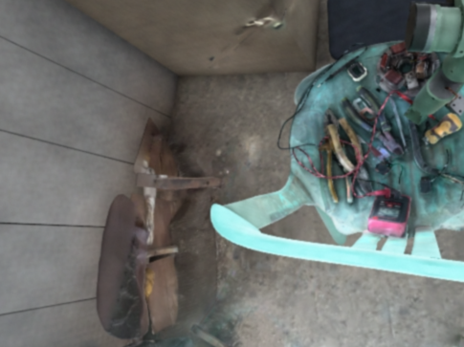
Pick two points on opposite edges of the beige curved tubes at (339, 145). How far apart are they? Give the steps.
Real size ≈ 10.4 cm
Edge pixels: (328, 125), (352, 170)
Size in the image = √((352 − 328)² + (170 − 125)²) = 51 px
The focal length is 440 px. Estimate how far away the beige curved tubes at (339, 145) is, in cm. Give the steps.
Depth = focal length × real size ÷ size in the image = 440 × 10.4 ÷ 51 = 89.7 cm
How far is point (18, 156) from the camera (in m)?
1.00
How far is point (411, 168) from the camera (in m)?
0.85
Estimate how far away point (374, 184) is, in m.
0.87
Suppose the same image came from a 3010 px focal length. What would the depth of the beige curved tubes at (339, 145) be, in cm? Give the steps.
Depth = focal length × real size ÷ size in the image = 3010 × 10.4 ÷ 51 = 613.8 cm
